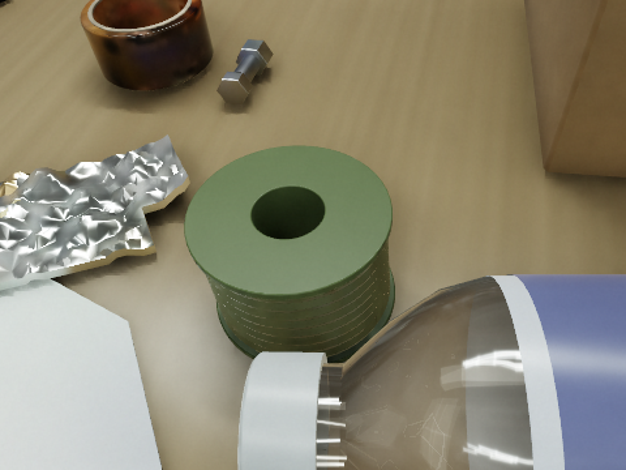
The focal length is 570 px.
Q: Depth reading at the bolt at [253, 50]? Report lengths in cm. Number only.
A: 23.0
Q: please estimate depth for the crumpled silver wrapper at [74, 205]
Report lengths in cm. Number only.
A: 18.7
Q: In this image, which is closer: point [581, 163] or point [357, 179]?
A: point [357, 179]
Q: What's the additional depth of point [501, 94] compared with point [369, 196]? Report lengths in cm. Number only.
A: 7.8
